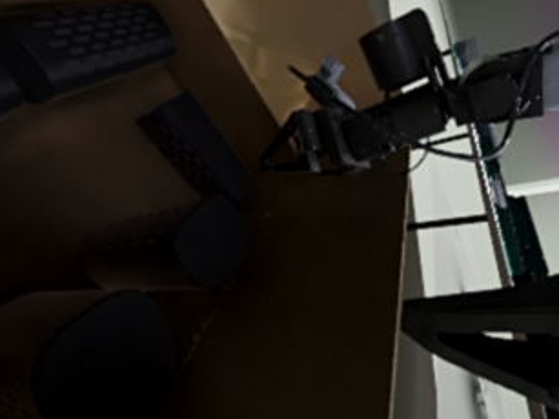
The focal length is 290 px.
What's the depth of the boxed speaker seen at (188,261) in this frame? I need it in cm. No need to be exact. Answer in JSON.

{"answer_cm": 33}

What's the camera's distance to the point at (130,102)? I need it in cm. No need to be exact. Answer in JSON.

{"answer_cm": 51}

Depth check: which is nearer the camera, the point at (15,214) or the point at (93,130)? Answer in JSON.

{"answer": "point at (15,214)"}

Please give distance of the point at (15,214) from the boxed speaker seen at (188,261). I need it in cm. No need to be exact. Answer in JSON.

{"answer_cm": 23}

